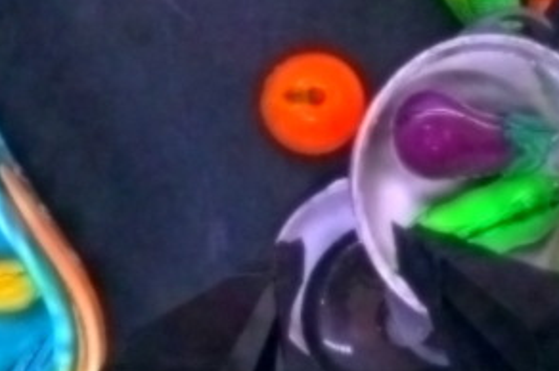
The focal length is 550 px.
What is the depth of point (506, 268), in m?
0.10
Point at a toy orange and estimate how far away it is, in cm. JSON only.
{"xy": [332, 98], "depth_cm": 28.9}
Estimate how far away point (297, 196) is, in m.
0.34
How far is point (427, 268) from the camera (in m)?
0.13
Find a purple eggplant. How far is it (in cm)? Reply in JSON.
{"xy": [410, 109], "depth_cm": 21.8}
